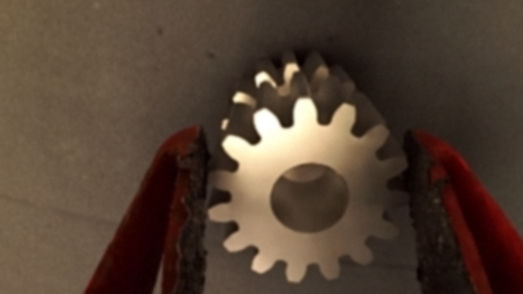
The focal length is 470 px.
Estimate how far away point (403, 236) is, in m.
0.160
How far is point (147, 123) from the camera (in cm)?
15.2
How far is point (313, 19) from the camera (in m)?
0.143
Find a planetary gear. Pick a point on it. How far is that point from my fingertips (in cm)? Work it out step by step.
Where the fingertips would meet: pixel (306, 153), depth ~ 10.5 cm
Planetary gear: pixel (250, 146), depth ~ 8.8 cm
Ahead = object depth - fingertip depth = 8.8 - 10.5 = -1.7 cm
Right of the fingertips ~ -1.2 cm
Down from the fingertips ~ -0.4 cm
Distance = sqrt(ahead**2 + right**2 + down**2) = sqrt((-1.7)**2 + (-1.2)**2 + (-0.4)**2) = 2.1 cm
